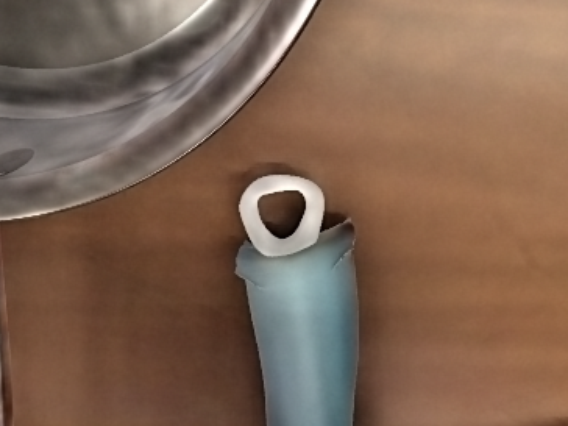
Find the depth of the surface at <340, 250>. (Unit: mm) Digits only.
78
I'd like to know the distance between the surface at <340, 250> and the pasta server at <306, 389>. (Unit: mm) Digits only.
26
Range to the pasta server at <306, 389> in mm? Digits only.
89
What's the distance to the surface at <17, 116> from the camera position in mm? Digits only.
77
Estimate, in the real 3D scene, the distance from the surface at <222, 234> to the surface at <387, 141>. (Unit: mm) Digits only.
32
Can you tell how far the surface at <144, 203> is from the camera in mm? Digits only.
88
